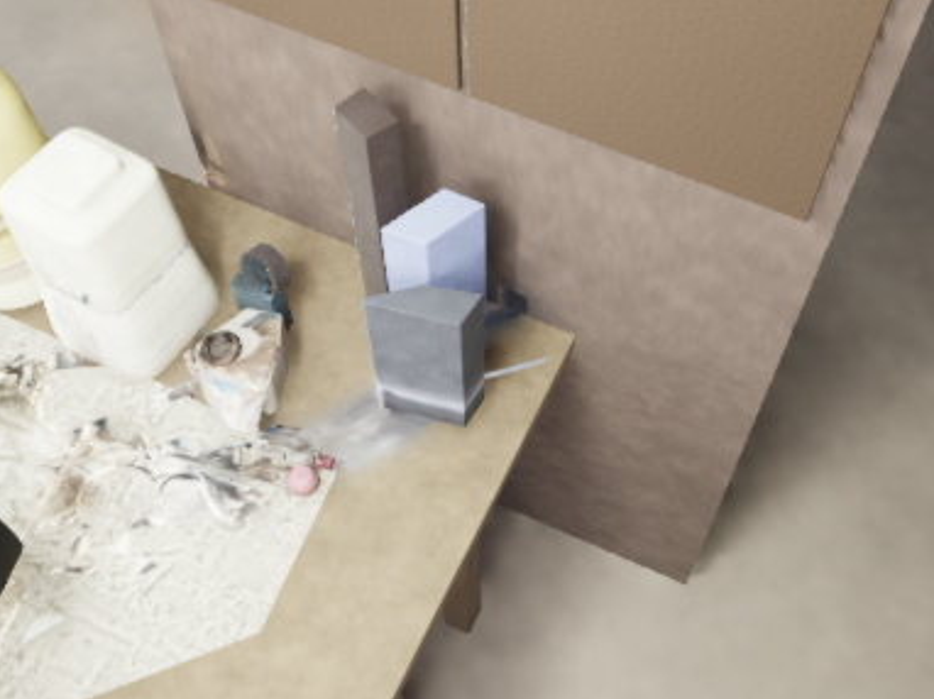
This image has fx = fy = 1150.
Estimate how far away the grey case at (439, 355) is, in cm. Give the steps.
Real size ≈ 13.2 cm
Opposite edges: (371, 355), (483, 355)
Size in pixels = 483 - 371 = 112 px
Depth = focal length * real size / size in pixels = 1150 * 13.2 / 112 = 135.5 cm
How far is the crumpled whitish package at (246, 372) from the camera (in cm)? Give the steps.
Real size ≈ 12.1 cm
Opposite edges: (208, 401), (288, 341)
Size in pixels = sqrt((288 - 208)^2 + (401 - 341)^2) = 100 px
Depth = focal length * real size / size in pixels = 1150 * 12.1 / 100 = 139.2 cm
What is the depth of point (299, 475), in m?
1.400
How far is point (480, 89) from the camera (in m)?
1.233
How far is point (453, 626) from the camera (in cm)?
204.5
